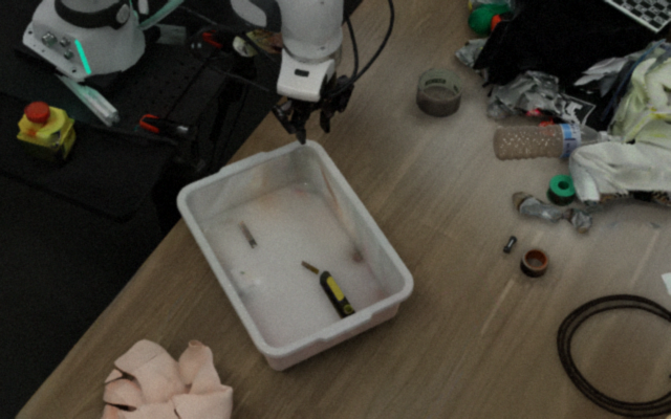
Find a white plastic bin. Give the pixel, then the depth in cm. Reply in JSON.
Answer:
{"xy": [260, 282], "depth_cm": 172.7}

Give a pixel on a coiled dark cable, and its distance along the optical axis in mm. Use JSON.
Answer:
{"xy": [572, 318], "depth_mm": 1688}

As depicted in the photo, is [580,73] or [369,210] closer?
[369,210]

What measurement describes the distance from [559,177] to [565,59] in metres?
0.249

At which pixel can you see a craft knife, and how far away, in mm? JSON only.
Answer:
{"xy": [324, 282], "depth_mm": 1712}

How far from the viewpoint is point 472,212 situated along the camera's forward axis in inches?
71.68

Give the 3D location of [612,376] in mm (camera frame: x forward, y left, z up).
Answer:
(1639, -435, -262)

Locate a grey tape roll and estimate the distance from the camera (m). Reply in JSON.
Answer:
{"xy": [435, 110], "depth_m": 1.930}

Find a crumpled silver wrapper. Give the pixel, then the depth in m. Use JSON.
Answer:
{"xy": [531, 90], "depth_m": 1.927}

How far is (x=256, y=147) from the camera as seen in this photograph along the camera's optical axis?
6.227 ft

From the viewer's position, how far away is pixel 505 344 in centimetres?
167.0

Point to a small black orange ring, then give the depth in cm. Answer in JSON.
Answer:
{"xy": [540, 256], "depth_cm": 175.3}

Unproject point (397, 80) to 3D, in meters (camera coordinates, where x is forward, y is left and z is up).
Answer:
(2.000, -0.119, 0.248)

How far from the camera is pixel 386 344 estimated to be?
1.666 m

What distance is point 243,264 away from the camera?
5.731 ft

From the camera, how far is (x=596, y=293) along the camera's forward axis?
172.7 cm

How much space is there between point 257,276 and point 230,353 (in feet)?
0.485

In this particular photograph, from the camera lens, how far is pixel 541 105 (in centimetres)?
190.6

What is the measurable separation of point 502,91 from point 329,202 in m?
0.407

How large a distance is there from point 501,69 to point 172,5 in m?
0.616

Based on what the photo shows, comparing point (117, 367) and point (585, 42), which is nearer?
point (117, 367)

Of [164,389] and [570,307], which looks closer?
[164,389]

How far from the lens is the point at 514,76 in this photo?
1.968 m
